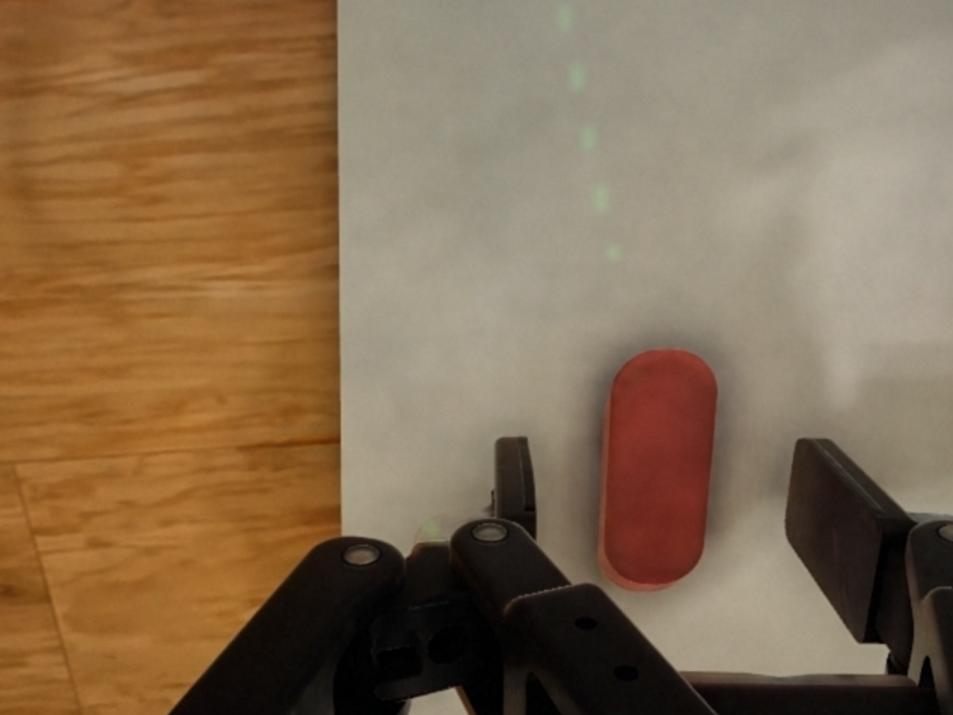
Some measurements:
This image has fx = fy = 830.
Compared with the jaws, the surface at (x=91, y=319) is off to the left.
To be level with the surface at (x=525, y=260), the gripper must still advance 13 millimeters.
Relative to my fingers, the surface at (x=525, y=260) is on my left.
